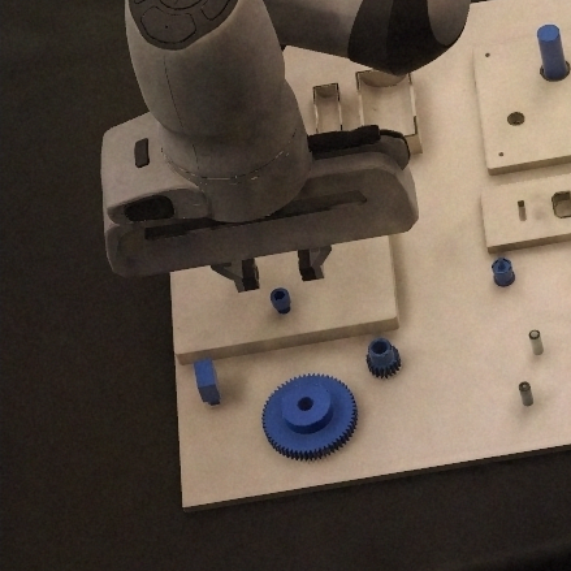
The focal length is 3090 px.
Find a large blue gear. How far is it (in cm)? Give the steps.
Pixel: (298, 415)
Opposite edges: (266, 435), (353, 398)
Size in the image = √((353 - 266)² + (435 - 398)²) = 95 px
Real size ≈ 6.1 cm
Distance = focal length · real size / size in the image = 3090 · 6.1 / 95 = 198.4 cm
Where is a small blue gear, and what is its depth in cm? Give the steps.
Pixel: (383, 351)
Opposite edges: (383, 338), (383, 376)
Size in the image = 376 - 338 = 38 px
Real size ≈ 2.6 cm
Distance = focal length · real size / size in the image = 3090 · 2.6 / 38 = 211.4 cm
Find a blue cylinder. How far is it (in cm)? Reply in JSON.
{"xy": [553, 51], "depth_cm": 212.4}
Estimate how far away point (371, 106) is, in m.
2.160
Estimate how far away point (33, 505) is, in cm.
202.1
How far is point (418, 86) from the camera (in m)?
2.171
